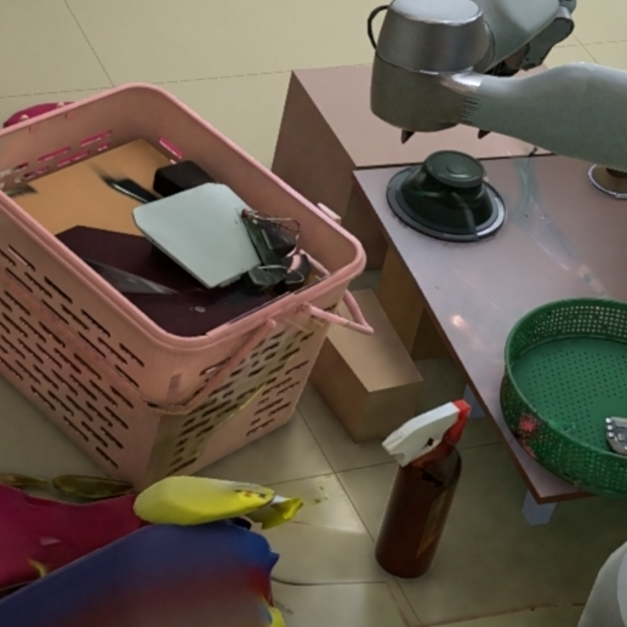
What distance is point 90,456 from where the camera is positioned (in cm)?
240.9

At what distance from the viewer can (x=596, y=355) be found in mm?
2424

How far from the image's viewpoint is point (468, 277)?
2.502m

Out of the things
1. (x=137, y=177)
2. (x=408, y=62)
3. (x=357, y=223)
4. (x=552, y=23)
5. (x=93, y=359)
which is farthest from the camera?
(x=357, y=223)

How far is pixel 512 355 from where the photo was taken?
237.7cm

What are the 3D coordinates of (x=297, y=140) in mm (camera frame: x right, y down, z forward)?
(-21, -235, 2790)

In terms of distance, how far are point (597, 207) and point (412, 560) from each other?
587 millimetres

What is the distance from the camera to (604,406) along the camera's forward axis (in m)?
2.357

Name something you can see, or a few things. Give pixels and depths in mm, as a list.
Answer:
- white cover (201,235): 2359 mm
- round speaker (454,191): 2542 mm

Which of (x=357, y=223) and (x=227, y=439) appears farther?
(x=357, y=223)

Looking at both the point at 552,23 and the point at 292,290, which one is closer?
the point at 552,23

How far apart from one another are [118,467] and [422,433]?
37.7 cm

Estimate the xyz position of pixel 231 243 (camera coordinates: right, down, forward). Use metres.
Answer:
(-0.095, -0.081, 2.376)

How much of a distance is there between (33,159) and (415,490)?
634 mm

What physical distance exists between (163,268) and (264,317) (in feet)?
0.517

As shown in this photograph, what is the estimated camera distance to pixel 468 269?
2.513 meters

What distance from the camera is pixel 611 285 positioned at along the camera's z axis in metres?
2.541

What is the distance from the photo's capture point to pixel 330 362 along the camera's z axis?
252.2 cm
